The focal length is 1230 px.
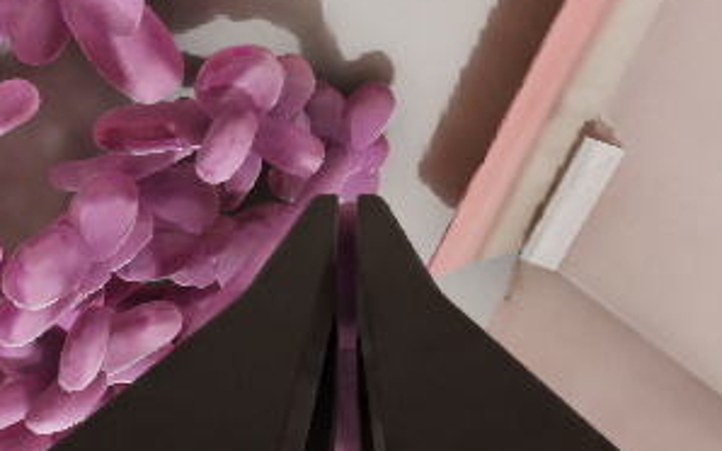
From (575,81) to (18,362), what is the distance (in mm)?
118

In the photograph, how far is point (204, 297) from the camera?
0.26m

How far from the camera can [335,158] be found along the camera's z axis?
234 mm

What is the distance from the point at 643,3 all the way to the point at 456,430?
0.15m

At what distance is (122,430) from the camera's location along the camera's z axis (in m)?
0.09

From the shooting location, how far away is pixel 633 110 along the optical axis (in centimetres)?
23.5

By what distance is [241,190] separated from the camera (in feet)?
0.82

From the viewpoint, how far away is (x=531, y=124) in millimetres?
235

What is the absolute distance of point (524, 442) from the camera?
3.58 inches

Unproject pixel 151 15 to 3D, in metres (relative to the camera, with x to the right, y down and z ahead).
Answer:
(-0.036, -0.036, 0.212)

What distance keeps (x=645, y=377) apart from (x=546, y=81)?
0.236 feet

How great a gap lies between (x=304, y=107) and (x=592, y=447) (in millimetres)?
153

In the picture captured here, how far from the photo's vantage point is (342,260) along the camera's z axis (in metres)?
0.15

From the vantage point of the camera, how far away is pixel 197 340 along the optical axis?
109 millimetres

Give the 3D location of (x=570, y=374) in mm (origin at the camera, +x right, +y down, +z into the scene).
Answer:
(44, 31, 262)

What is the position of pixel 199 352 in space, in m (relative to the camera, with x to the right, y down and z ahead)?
(-0.014, 0.011, 0.106)
